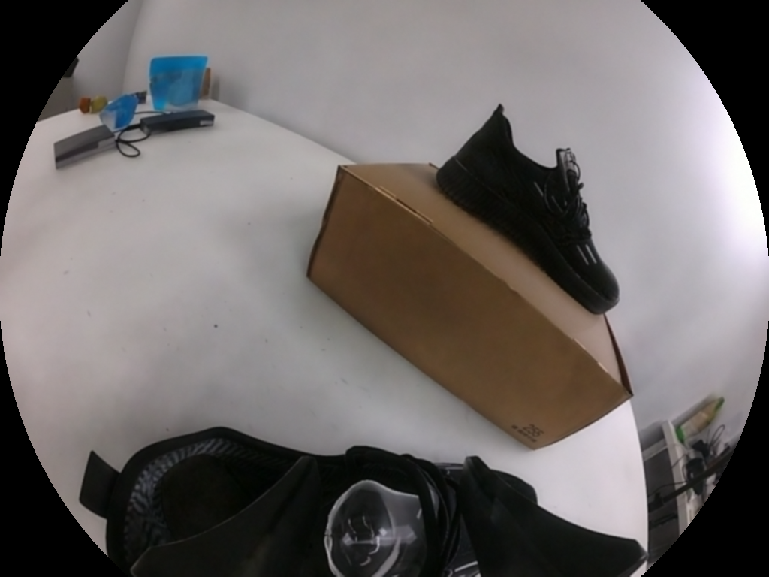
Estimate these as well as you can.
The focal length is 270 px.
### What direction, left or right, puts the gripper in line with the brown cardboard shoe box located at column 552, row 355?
right

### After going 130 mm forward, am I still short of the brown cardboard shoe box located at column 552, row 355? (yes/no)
No.

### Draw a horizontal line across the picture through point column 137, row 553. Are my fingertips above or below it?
Above.

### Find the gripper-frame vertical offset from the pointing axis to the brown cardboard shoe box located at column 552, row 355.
11 mm up.

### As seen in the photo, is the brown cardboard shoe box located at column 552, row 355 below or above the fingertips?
Above.

